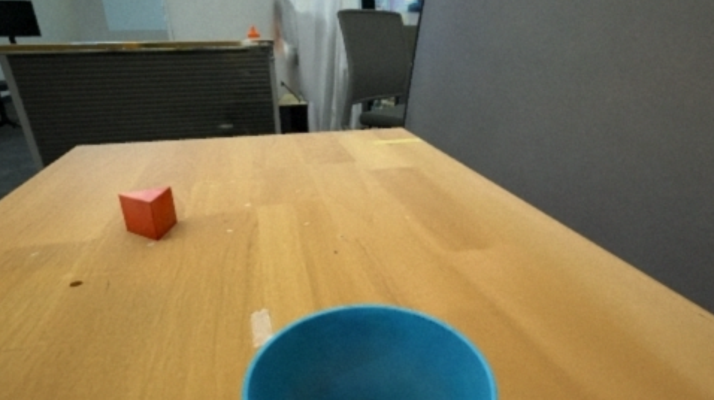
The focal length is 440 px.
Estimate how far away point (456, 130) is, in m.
1.11
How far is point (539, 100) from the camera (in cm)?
78.1
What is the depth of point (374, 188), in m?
0.56
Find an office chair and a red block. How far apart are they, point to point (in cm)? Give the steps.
Office chair: pixel (396, 115), depth: about 197.2 cm
Red block: pixel (141, 208), depth: about 41.2 cm
Gap in the image plane: about 64.0 cm
Depth gap = 197.2 - 41.2 = 156.0 cm
Total distance = sqrt(gap in the image plane^2 + depth gap^2) = sqrt(64.0^2 + 156.0^2) = 168.6 cm
